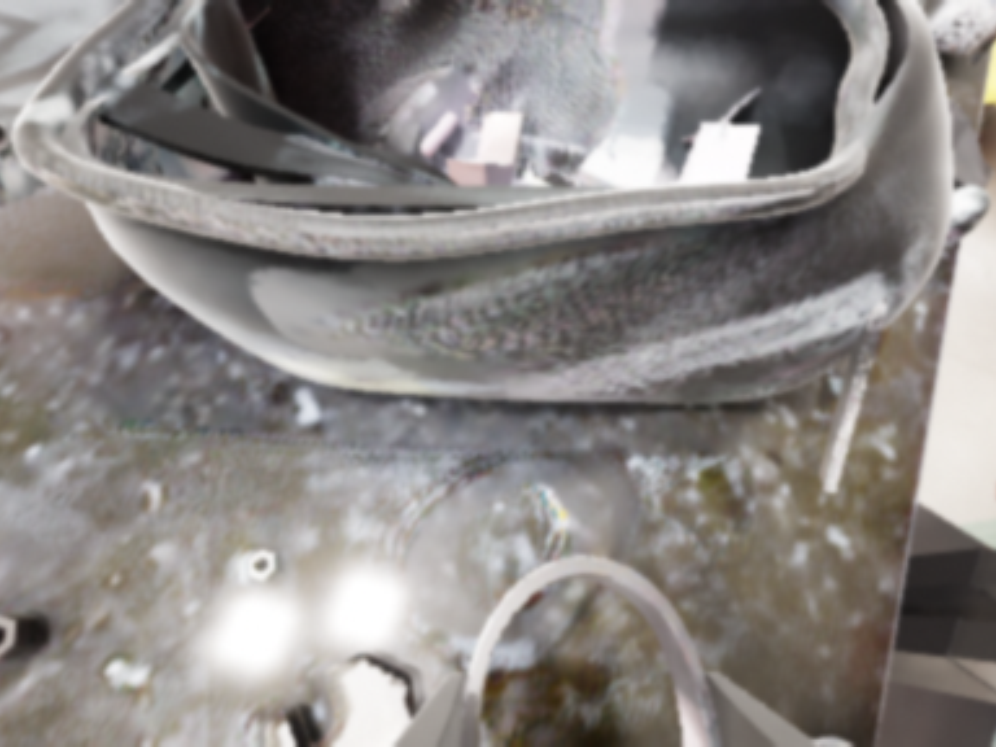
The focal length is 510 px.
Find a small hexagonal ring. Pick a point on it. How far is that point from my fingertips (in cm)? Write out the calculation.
Where the fingertips would meet: pixel (582, 700), depth ≈ 9.7 cm
Small hexagonal ring: pixel (3, 639), depth ≈ 15.0 cm
Forward = object depth - fingertip depth = 15.0 - 9.7 = 5.3 cm
Right of the fingertips ≈ -16.6 cm
Down from the fingertips ≈ 1.6 cm
Distance = √(forward² + right² + down²) = √(5.3² + (-16.6)² + 1.6²) = 17.5 cm
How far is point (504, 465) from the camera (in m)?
0.178
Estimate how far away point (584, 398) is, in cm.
17.3
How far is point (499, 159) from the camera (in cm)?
20.4
